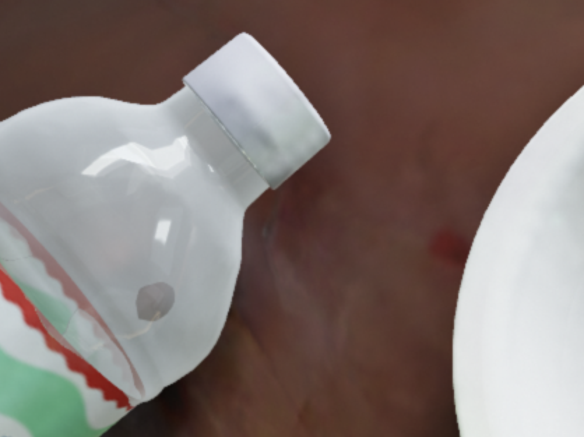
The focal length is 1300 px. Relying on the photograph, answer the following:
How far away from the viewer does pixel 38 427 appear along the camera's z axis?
24.8cm

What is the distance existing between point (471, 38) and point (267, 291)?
2.95 inches

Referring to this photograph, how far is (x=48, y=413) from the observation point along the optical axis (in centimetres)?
24.8

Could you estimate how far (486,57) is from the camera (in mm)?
295

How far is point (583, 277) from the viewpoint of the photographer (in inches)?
9.94

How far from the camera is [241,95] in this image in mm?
257

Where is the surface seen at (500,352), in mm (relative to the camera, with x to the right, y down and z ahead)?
(37, 24, 232)

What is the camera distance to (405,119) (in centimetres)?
29.5

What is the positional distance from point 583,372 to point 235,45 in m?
0.095

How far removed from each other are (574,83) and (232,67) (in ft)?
0.258

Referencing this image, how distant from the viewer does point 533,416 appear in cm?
23.3

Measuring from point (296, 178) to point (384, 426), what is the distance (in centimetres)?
6.3

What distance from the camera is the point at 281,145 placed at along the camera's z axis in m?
0.260

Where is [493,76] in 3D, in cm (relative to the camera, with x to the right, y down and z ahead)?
(4.6, -3.2, 29.2)

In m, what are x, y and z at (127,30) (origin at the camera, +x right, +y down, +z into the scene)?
(-0.042, -0.048, 0.331)

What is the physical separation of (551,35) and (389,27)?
0.127ft

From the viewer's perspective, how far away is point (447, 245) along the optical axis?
0.280m

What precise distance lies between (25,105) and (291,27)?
2.83 inches
